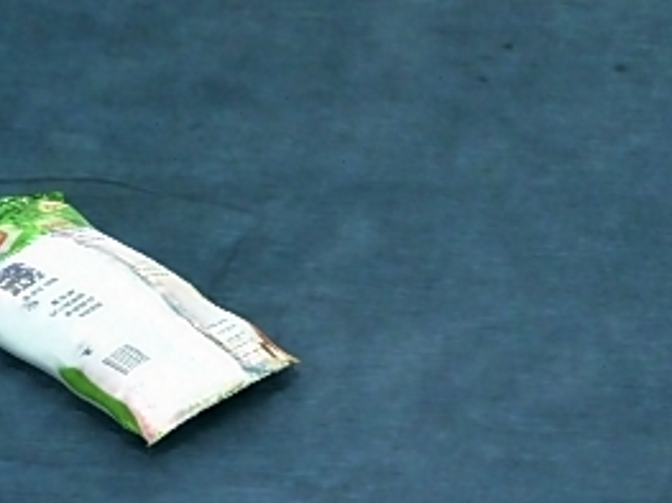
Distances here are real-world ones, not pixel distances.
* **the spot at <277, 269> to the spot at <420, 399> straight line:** 0.13 m.
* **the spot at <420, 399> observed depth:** 2.74 m.
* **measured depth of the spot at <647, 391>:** 2.73 m.
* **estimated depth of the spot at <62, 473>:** 2.70 m.
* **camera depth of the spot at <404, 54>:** 2.99 m.
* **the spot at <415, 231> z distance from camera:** 2.85 m.
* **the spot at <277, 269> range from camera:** 2.83 m.
